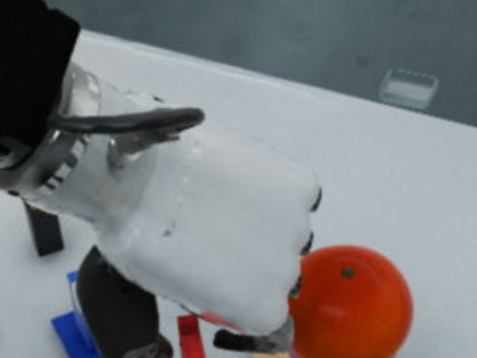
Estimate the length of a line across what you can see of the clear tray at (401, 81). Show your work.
Actual size ≈ 10.1 cm
Edges: (381, 83), (433, 94)
Apparent size = √((433 - 381)² + (94 - 83)²) = 53 px
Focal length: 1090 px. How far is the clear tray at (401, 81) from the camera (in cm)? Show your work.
Depth = focal length · actual size / apparent size = 1090 · 10.1 / 53 = 207.7 cm
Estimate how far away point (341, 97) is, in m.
0.90
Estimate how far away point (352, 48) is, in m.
2.12
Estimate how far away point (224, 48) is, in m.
2.15
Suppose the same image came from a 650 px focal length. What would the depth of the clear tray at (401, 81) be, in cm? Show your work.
Depth = focal length · actual size / apparent size = 650 · 10.1 / 53 = 123.9 cm
